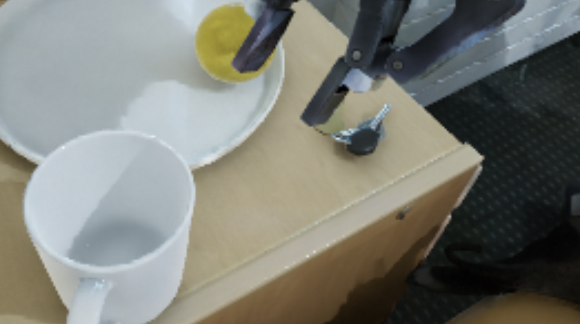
The distance from the camera to the white mug at 125,236 is 41.0 cm.
From the image, the width of the white mug at 125,236 is estimated at 8.0 cm.
Taking its longest dimension, the white mug at 125,236 measures about 11.9 cm.
